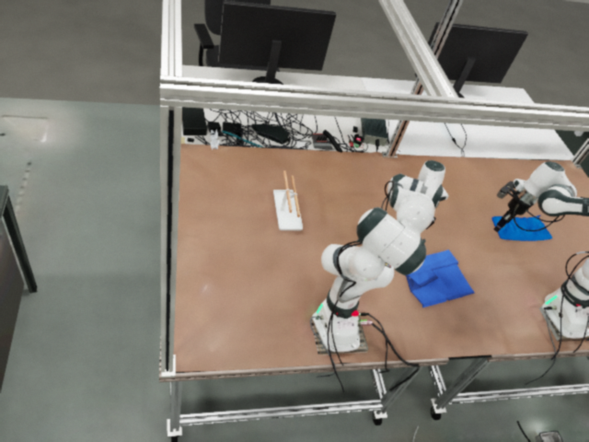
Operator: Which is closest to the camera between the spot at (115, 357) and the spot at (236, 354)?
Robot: The spot at (236, 354)
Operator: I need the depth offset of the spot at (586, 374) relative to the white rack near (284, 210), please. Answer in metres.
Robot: 0.63 metres
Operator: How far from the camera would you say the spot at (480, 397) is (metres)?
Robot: 2.59 metres
